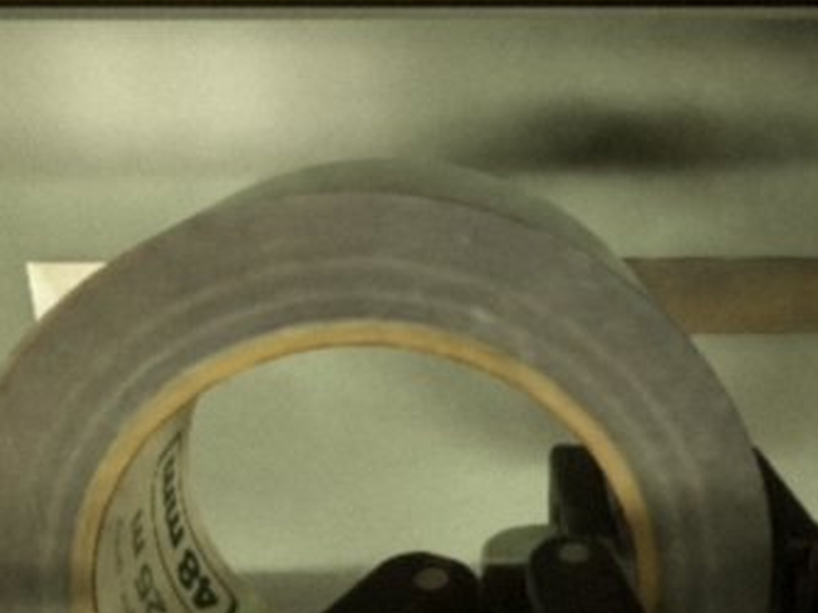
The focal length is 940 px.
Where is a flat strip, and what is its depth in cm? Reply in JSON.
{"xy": [686, 280], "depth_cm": 31.0}
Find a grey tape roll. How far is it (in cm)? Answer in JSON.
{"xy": [348, 256], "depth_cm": 11.6}
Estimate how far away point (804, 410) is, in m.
0.331
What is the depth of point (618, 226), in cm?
30.6
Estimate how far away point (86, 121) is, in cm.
28.5
